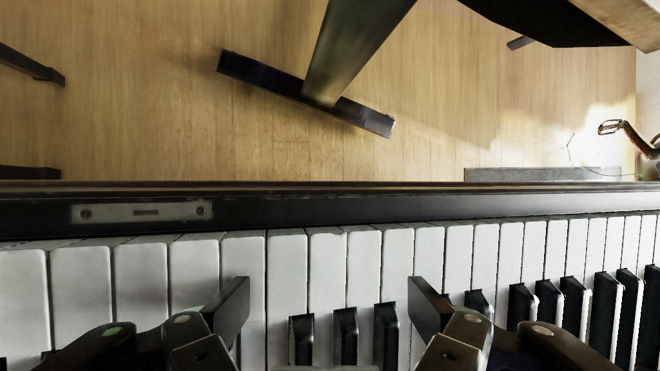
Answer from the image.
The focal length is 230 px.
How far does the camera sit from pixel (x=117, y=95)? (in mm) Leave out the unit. 735
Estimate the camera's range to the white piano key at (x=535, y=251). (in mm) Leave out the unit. 178
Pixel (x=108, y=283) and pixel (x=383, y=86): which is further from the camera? pixel (x=383, y=86)
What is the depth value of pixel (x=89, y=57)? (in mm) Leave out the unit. 716
